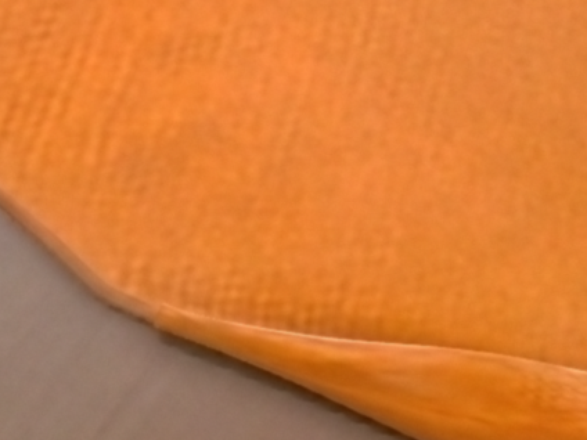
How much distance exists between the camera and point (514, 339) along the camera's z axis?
0.668 ft

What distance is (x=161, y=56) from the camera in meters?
0.21

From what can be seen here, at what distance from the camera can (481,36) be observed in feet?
0.71

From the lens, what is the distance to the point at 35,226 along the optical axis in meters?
0.20

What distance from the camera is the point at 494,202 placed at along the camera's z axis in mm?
209

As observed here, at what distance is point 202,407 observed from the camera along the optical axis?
7.76 inches

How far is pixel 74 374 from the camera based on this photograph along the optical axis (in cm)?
19.6

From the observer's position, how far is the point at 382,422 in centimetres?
19.7

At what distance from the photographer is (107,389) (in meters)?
0.20
